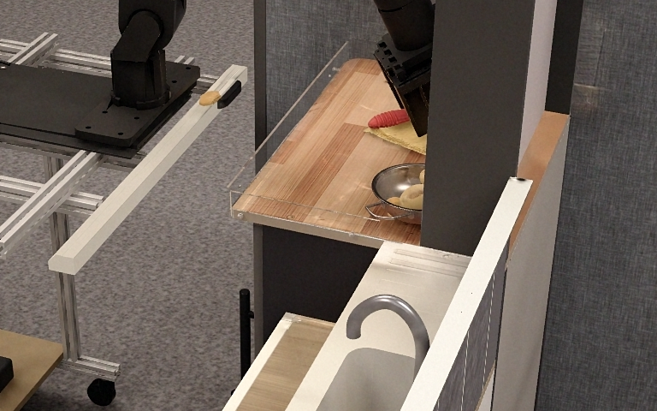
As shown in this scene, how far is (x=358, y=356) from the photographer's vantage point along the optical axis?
1207mm

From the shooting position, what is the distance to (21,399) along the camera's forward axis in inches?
75.76

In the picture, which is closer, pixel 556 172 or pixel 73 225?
pixel 556 172

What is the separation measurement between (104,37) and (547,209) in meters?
1.856

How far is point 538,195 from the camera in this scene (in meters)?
1.467

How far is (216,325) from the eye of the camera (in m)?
2.230

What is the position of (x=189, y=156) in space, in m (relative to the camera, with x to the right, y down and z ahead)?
(-0.280, -0.099, 2.715)

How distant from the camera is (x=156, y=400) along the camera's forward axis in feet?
6.774

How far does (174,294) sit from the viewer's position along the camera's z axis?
2.305m

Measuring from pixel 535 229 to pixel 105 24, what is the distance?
78.05 inches

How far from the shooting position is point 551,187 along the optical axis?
1.563m

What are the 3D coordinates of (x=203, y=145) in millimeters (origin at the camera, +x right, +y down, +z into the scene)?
(-256, -123, 2756)

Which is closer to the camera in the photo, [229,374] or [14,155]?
[229,374]

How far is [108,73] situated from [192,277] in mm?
680

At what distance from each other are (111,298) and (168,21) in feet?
2.979

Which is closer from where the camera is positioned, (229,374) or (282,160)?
(282,160)

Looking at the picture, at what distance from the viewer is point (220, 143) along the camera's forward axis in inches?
108.81

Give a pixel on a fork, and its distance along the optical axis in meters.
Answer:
(373,122), 1.542 meters
